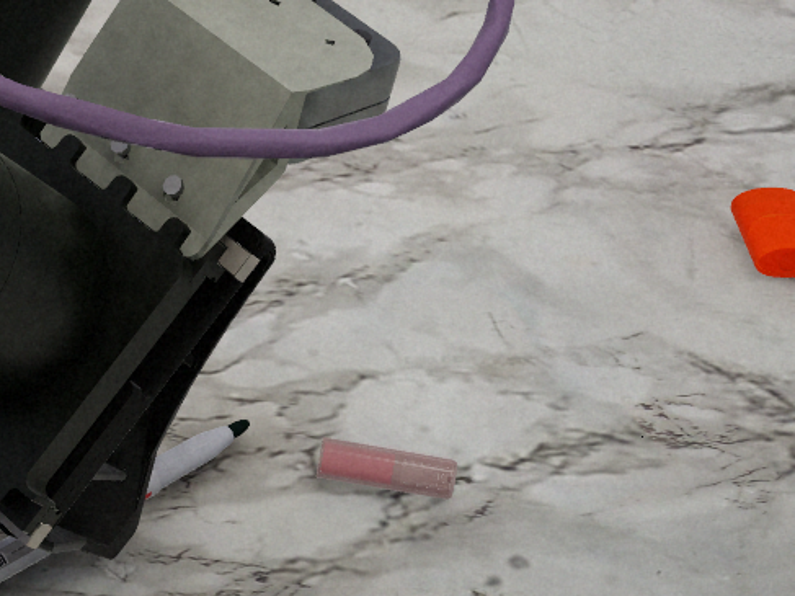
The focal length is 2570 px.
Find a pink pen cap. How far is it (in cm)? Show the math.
Pixel: (441, 469)
Edges: (320, 456), (455, 478)
Apparent size = sqrt((455 - 320)^2 + (478 - 456)^2) = 137 px
True size: about 4.1 cm
Distance = focal length * true size / apparent size = 2570 * 4.1 / 137 = 76.9 cm
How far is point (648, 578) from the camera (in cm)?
76.5
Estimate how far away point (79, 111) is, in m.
0.486
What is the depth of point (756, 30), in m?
0.979
